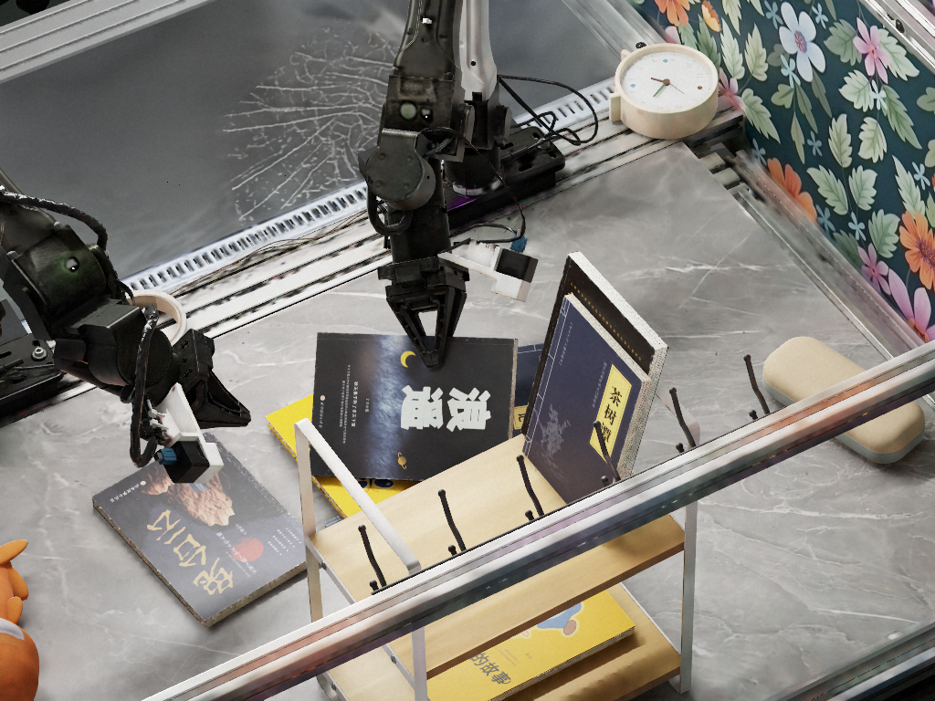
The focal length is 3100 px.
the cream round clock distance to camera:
11 ft
